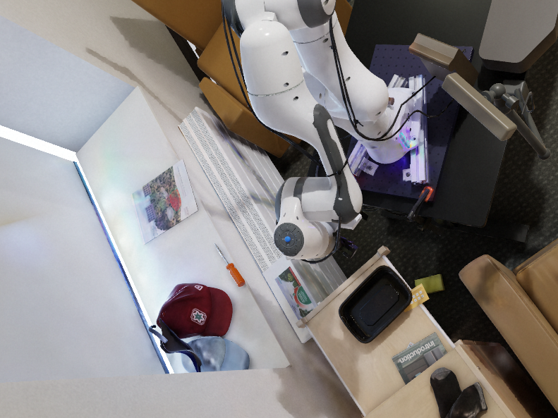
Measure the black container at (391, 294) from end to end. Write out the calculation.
Physical span ≈ 22.7 cm
Endpoints: (348, 330), (401, 278)
Apparent span = √((401 − 348)² + (330 − 278)²) = 74 px
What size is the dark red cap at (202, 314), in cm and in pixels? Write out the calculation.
Physical span ≈ 23.3 cm
Endpoints: (162, 303), (230, 322)
Apparent span = √((230 − 162)² + (322 − 303)²) = 71 px
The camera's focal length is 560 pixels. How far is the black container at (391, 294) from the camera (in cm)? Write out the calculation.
Depth = focal length × physical span ÷ apparent span = 560 × 22.7 ÷ 74 = 171.8 cm
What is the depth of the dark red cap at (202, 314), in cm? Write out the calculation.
Depth = focal length × physical span ÷ apparent span = 560 × 23.3 ÷ 71 = 183.8 cm
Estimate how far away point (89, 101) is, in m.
2.169
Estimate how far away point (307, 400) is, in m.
1.706
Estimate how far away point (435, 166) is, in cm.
160.4
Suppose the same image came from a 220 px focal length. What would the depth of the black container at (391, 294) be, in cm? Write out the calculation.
Depth = focal length × physical span ÷ apparent span = 220 × 22.7 ÷ 74 = 67.5 cm
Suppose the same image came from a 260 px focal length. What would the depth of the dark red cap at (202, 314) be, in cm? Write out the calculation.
Depth = focal length × physical span ÷ apparent span = 260 × 23.3 ÷ 71 = 85.3 cm
